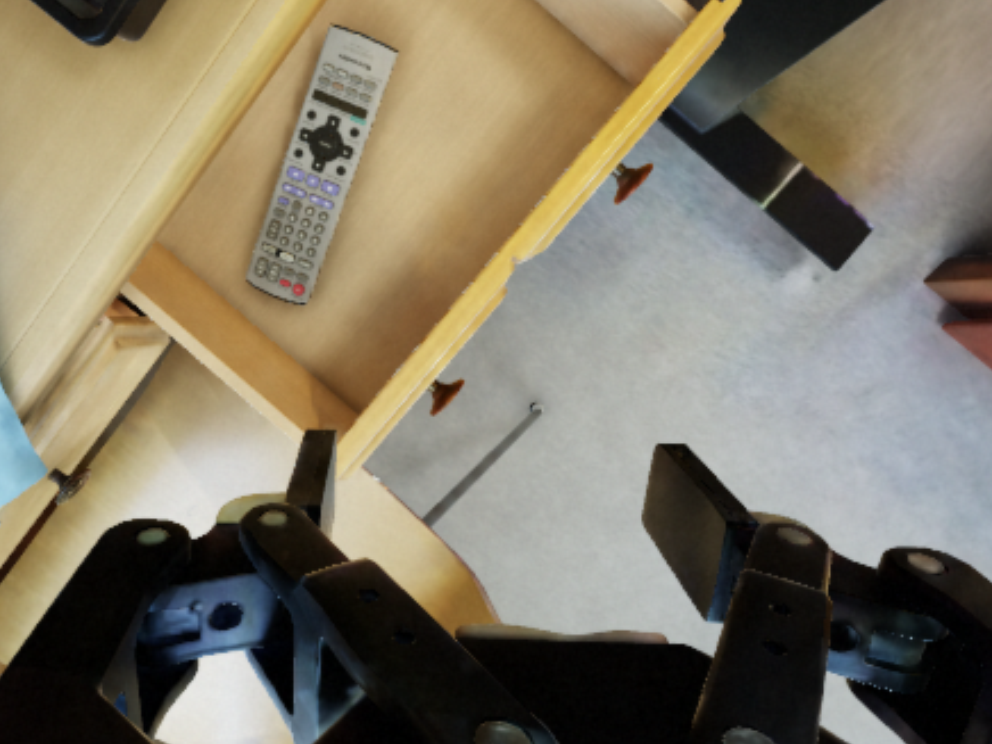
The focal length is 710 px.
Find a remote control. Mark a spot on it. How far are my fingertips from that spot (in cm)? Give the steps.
Where the fingertips would meet: at (488, 460), depth ≈ 17.3 cm
Remote control: at (278, 253), depth ≈ 52.9 cm
Ahead = object depth - fingertip depth = 52.9 - 17.3 = 35.6 cm
Right of the fingertips ≈ -11.0 cm
Down from the fingertips ≈ -11.8 cm
Straight-line distance = √(ahead² + right² + down²) = √(35.6² + (-11.0)² + (-11.8)²) = 39.1 cm
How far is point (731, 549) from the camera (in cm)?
13.0
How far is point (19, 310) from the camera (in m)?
0.39
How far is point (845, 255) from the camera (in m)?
0.95
